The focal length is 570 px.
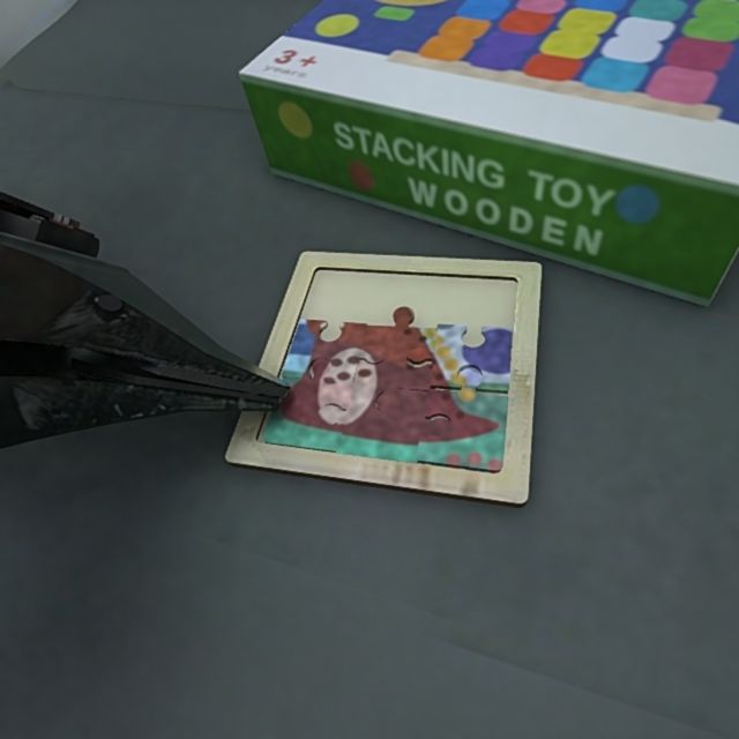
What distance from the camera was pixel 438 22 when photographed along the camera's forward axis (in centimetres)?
26.4

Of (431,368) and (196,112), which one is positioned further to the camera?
(196,112)

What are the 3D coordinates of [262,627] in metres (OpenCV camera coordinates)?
(-0.034, 0.082, 0.179)

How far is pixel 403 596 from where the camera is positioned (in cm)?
17.8

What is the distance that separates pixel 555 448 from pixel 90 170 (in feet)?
1.016

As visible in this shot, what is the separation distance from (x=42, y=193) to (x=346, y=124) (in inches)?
7.87

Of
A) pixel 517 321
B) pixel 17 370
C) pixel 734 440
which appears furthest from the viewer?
pixel 517 321

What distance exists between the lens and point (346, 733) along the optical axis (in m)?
0.160

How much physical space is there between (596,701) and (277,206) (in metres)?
0.251

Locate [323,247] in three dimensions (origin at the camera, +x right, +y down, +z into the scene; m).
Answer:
(-0.022, -0.059, 0.273)

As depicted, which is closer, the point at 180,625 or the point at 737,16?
the point at 180,625

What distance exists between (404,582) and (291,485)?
0.175 ft

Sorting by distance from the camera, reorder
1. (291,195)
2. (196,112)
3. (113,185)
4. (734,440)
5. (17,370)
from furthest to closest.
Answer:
(196,112), (113,185), (291,195), (734,440), (17,370)

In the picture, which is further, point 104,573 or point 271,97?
point 271,97

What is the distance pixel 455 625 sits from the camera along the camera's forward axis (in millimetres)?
171

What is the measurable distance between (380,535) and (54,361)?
0.377 ft

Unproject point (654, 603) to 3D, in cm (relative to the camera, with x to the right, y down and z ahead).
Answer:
(8.4, 6.9, 16.7)

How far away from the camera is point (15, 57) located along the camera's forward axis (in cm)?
44.5

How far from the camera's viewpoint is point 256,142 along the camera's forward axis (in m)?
0.331

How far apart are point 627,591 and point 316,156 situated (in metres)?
0.229

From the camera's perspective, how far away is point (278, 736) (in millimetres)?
162

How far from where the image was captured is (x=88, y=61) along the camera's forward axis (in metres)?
0.422

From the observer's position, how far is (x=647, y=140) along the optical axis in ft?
0.648
